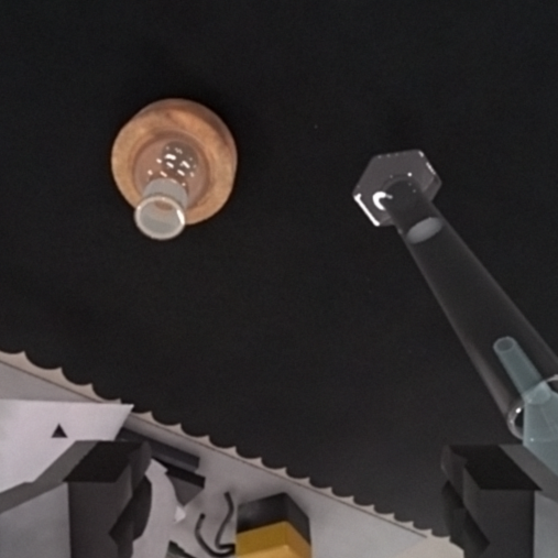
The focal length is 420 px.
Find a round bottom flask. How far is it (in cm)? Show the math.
Position in the image: (165, 179)
Edges: (135, 187), (208, 187)
Apparent size = 208 - 135 = 73 px
True size ≈ 4.3 cm
Depth = focal length · true size / apparent size = 420 · 4.3 / 73 = 24.7 cm
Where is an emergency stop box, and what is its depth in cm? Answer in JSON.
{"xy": [282, 556], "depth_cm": 47.2}
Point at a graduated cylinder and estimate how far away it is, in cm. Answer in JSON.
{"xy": [450, 275], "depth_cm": 19.5}
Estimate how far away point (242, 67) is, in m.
0.265
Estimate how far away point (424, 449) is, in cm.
47.2
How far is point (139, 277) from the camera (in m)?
0.350
